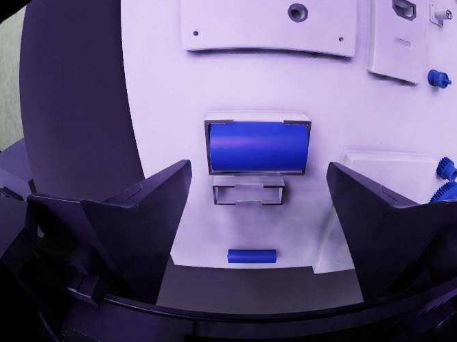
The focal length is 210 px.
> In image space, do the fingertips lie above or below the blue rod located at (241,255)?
Above
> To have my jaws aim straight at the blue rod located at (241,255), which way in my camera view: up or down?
down
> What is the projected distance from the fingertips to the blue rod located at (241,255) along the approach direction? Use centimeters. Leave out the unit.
3.5
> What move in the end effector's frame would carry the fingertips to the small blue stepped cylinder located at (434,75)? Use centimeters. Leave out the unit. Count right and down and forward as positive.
14.4, -6.7, 4.0
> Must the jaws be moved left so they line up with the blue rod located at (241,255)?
Yep
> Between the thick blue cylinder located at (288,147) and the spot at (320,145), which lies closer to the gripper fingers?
thick blue cylinder located at (288,147)
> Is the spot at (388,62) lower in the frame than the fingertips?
Nope
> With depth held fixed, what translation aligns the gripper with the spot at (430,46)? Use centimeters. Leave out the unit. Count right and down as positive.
14.2, -9.1
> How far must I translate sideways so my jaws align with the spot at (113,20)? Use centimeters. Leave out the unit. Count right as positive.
-10.6
